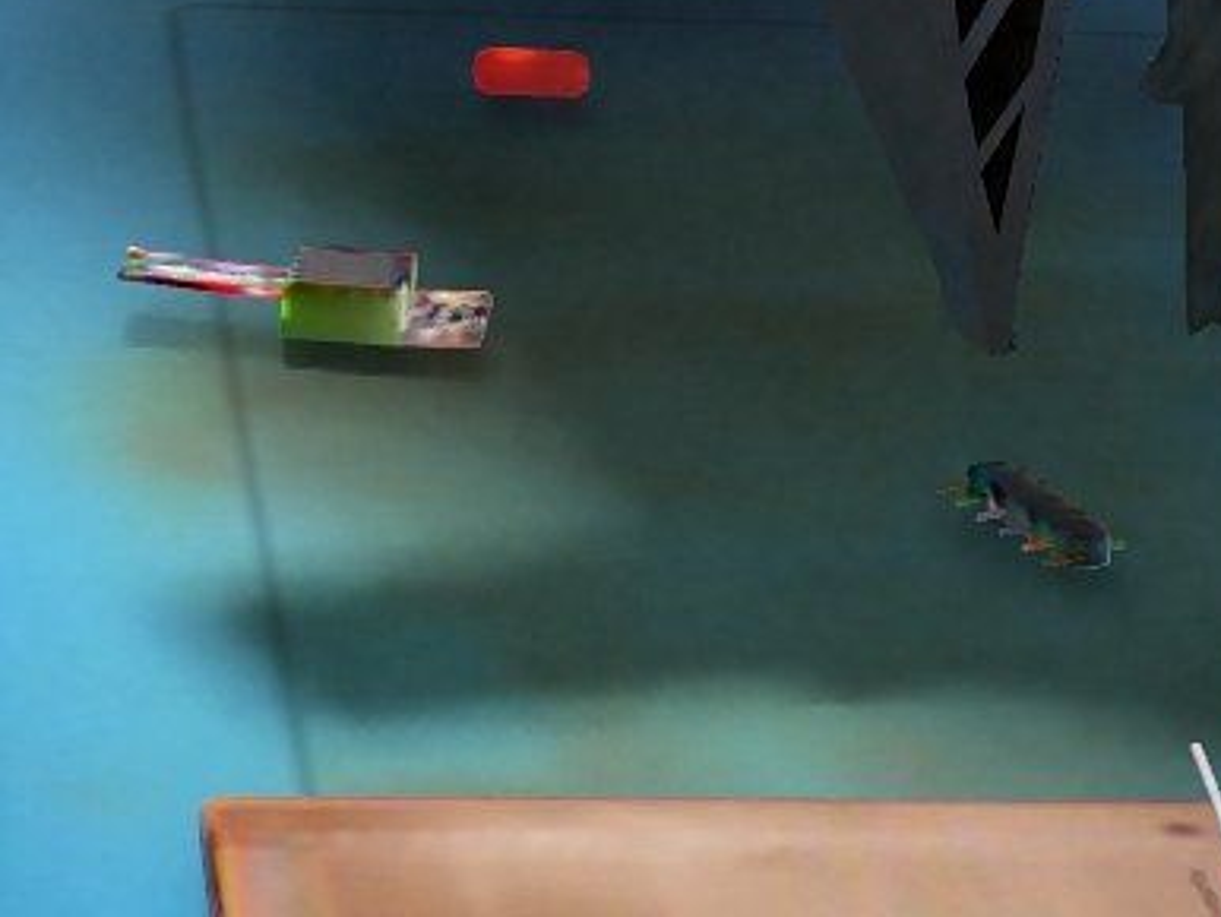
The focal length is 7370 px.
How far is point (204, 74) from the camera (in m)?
0.633
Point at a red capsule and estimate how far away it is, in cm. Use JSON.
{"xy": [570, 64], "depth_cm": 63.0}
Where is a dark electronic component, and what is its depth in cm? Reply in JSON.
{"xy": [1070, 539], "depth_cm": 53.6}
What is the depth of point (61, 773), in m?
0.490
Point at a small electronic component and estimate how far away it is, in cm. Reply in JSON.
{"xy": [327, 276], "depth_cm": 56.7}
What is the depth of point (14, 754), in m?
0.492
